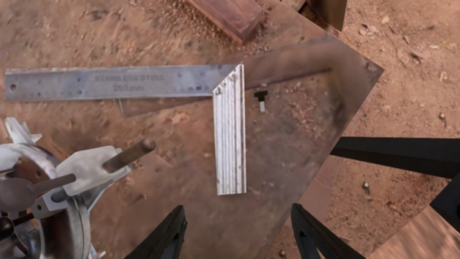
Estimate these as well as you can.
Would you say the small dark thumb screw at pixel 264,93 is less than 0.06 m from the gripper's fingertips? (yes/no) No.
the depth at the spot at 141,67? No need to be exact. 0.16 m.
How far forward until the jaws are level with the steel try square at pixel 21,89? No need to be exact. 0.11 m.
lateral/vertical alignment correction for the steel try square
No need to be exact. 0.26 m left; 0.07 m up.
What depth does the camera see the spot at 239,163 at? No need to be exact. 0.15 m.
Give me the in-plane correction for aiming the gripper at the spot at 141,67. No need to be exact. 0.11 m left; 0.09 m up.
In this picture, the spot at 368,153 is left of the gripper or right? Right.
